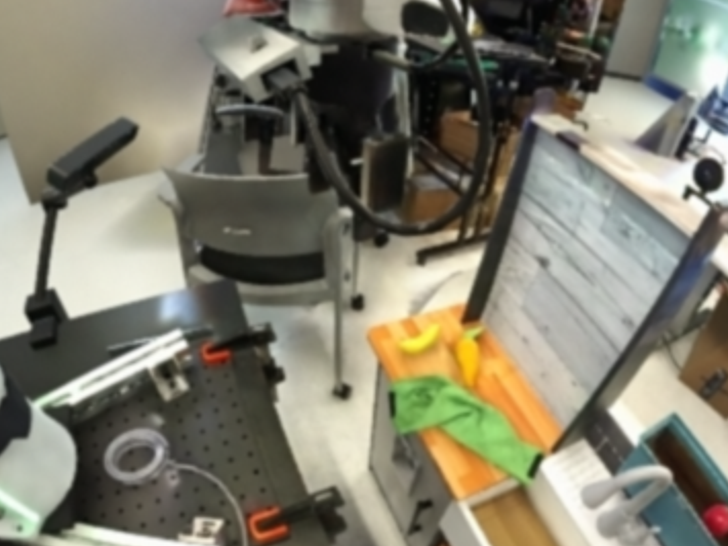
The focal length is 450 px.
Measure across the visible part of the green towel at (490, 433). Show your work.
True size ≈ 30.2 cm
Opposite edges: (389, 391), (545, 456)
Size in pixels = √((545 - 389)² + (456 - 391)²) = 169 px
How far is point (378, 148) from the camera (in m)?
0.288
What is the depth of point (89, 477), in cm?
43.6
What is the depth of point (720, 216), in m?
0.415
